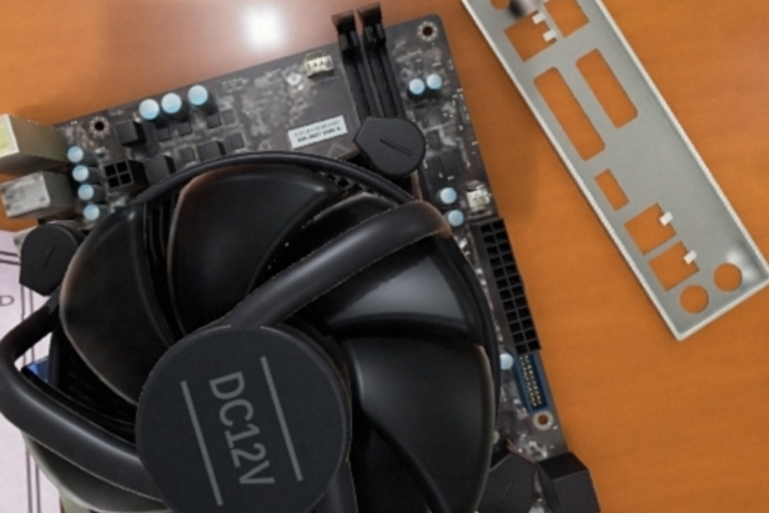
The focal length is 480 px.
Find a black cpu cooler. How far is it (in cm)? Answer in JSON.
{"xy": [299, 343], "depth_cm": 7.1}
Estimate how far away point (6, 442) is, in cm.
18.7
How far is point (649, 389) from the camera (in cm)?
19.2
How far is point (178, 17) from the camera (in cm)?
19.0
